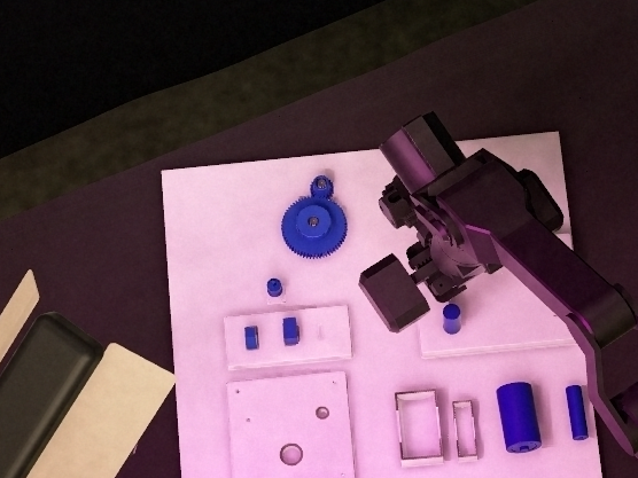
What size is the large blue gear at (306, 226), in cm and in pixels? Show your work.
Physical span ≈ 6.3 cm
Edge pixels: (281, 226), (347, 226)
Apparent span = 347 - 281 = 66 px
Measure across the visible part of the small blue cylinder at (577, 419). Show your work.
Physical span ≈ 5.1 cm
Edge pixels: (572, 385), (581, 440)
Apparent span = √((581 - 572)² + (440 - 385)²) = 56 px
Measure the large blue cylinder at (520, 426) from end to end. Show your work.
Physical span ≈ 6.4 cm
Edge pixels: (512, 382), (525, 452)
Apparent span = √((525 - 512)² + (452 - 382)²) = 71 px
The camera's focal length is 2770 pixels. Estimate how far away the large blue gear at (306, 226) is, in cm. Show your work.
Depth = focal length · physical span / apparent span = 2770 · 6.3 / 66 = 264.4 cm
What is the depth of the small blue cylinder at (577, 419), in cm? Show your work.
Depth = focal length · physical span / apparent span = 2770 · 5.1 / 56 = 252.3 cm
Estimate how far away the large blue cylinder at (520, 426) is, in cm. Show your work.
Depth = focal length · physical span / apparent span = 2770 · 6.4 / 71 = 249.7 cm
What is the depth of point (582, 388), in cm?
255.4
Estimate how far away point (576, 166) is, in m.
2.64
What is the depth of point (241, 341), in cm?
259.3
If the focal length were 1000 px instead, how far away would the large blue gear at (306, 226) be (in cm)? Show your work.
Depth = focal length · physical span / apparent span = 1000 · 6.3 / 66 = 95.5 cm
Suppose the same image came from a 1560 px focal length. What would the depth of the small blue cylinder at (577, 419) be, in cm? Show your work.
Depth = focal length · physical span / apparent span = 1560 · 5.1 / 56 = 142.1 cm
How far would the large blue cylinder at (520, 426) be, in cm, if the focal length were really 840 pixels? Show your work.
Depth = focal length · physical span / apparent span = 840 · 6.4 / 71 = 75.7 cm
